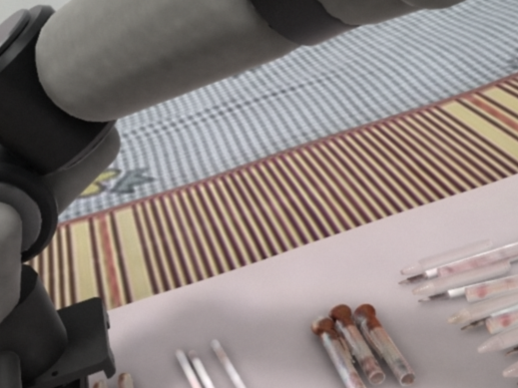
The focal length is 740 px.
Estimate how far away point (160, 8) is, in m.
0.260
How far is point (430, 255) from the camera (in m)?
0.590
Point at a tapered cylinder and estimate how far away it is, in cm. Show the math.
Location: (492, 268)
Opposite edges: (412, 292), (509, 264)
Span in the image = sqrt((509 - 412)^2 + (292 - 264)^2) = 101 px
Physical span: about 7.3 cm
Distance from the camera = focal length * physical span / span in the image = 740 * 7.3 / 101 = 53.5 cm
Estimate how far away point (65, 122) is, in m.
0.337
